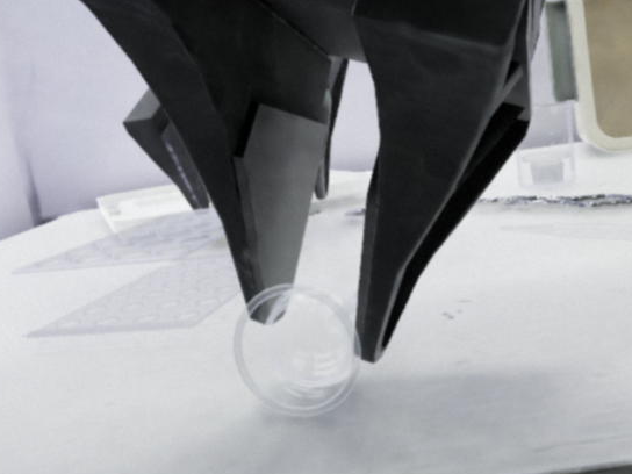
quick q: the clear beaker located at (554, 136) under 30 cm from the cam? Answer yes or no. No.
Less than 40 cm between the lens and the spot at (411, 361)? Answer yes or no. Yes.
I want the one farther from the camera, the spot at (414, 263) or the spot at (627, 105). spot at (627, 105)
